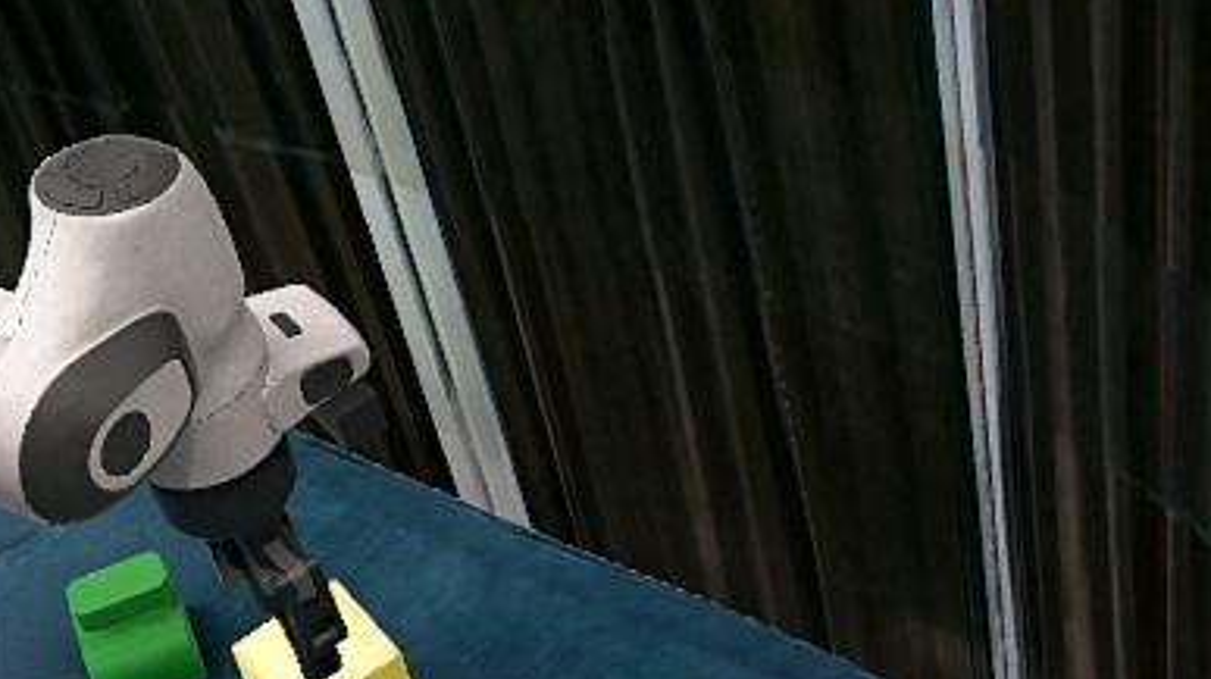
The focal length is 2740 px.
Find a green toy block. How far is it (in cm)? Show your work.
Location: (117, 649)
Opposite edges: (81, 650), (184, 611)
Span in pixels = √((184 - 81)² + (650 - 611)²) = 110 px
Real span ≈ 6.5 cm
Depth = focal length · real span / span in pixels = 2740 · 6.5 / 110 = 161.9 cm
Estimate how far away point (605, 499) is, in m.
2.294
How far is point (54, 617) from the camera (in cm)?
169.3
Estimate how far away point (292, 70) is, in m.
2.064
